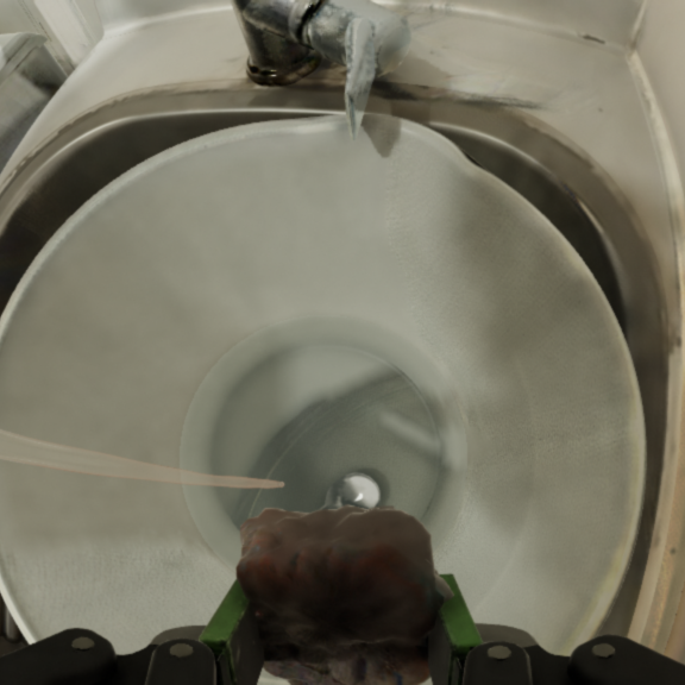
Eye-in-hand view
Prompt: Report the horizontal and vertical correction that brings the gripper in line with the grey metal tap near <358, 46>. Answer in a sentence.
Response: Go 0.004 metres to the right and 0.195 metres up.

Prompt: How far forward, along the gripper's axis, is the grey metal tap near <358, 46> from the tips of the jaws? Tell me briefly.
Response: 0.017 metres from the fingertips.

